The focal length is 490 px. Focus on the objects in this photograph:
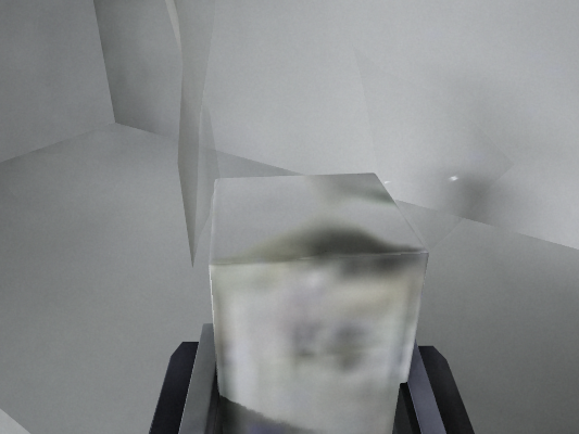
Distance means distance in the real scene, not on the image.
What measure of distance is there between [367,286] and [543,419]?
15.4 centimetres

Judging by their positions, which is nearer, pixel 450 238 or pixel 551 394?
pixel 551 394

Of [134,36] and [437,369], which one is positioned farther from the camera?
[134,36]

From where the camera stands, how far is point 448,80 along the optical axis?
302mm

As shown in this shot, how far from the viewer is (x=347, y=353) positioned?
0.097 meters

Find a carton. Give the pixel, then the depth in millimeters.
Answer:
[332,326], 93 millimeters

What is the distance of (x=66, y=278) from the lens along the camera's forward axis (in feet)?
0.897

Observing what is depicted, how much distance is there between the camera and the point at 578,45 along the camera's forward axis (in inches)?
10.17

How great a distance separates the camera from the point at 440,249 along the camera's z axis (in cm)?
30.2

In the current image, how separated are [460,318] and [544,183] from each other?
0.364ft

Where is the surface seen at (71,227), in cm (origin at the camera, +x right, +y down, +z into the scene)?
(-14.5, 0.7, 32.1)

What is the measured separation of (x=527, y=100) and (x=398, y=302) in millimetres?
239

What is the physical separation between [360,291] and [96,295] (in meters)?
0.209

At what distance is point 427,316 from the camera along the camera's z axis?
9.78 inches

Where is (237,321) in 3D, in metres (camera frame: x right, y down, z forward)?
(-0.010, 0.019, 0.090)

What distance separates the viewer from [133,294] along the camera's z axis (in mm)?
261

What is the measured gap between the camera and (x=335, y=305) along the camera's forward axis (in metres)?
0.091
